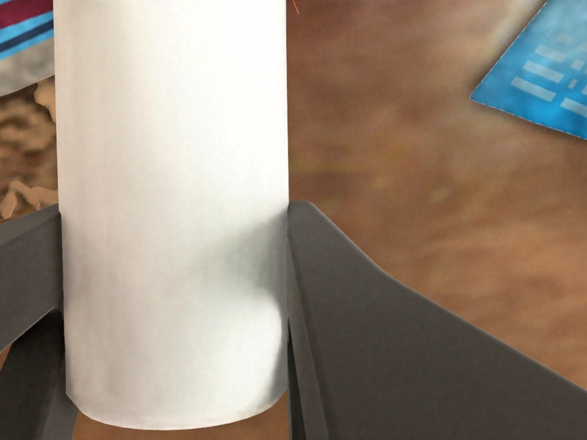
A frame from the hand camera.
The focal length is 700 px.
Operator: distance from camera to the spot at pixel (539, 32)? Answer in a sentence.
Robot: It's 5.8 in away.
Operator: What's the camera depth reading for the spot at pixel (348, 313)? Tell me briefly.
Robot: About 1.8 in from the camera.
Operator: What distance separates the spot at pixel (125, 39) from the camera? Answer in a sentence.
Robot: The depth is 2.8 in.
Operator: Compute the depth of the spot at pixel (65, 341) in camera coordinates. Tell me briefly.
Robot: Roughly 3.2 in.
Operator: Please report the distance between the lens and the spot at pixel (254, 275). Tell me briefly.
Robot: About 3.0 in.
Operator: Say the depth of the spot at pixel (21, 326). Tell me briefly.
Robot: Close to 2.7 in.
